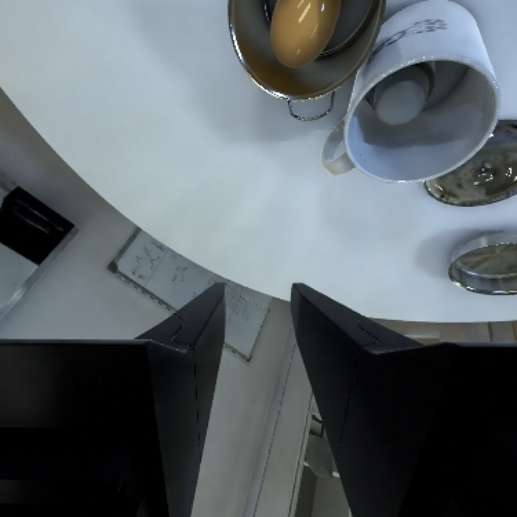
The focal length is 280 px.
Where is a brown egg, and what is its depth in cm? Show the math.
Position in the image: (294, 21)
Endpoints: (270, 31), (333, 31)
Apparent size = 333 - 270 = 63 px
Actual size ≈ 4.5 cm
Distance = focal length × actual size / apparent size = 280 × 4.5 / 63 = 20.0 cm
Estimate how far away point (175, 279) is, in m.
1.35
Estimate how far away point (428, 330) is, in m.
1.28
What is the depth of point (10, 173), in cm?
102.0
